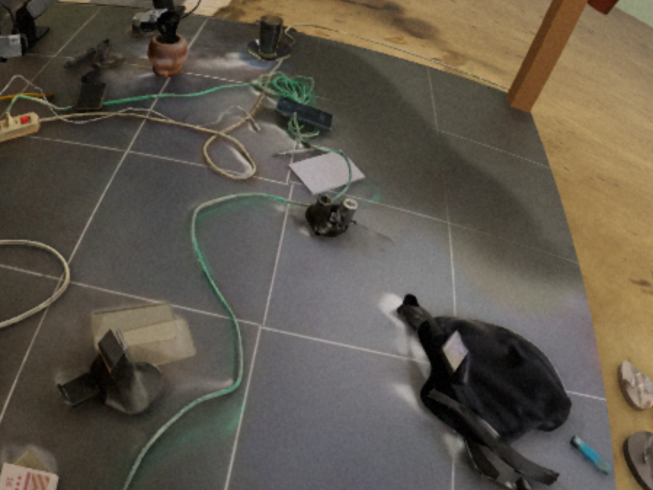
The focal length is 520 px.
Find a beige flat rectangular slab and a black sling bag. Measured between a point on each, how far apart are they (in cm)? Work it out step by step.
Beige flat rectangular slab: pixel (173, 348), depth ≈ 92.5 cm
Black sling bag: pixel (506, 397), depth ≈ 90.4 cm
Offset in the image plane ≈ 63.6 cm
Depth offset = 92.5 - 90.4 = 2.1 cm
Total distance = √(offset in the image plane² + depth offset²) = √(63.6² + 2.1²) = 63.6 cm
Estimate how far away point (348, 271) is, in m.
1.079
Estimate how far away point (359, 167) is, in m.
1.270
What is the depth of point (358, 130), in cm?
136.1
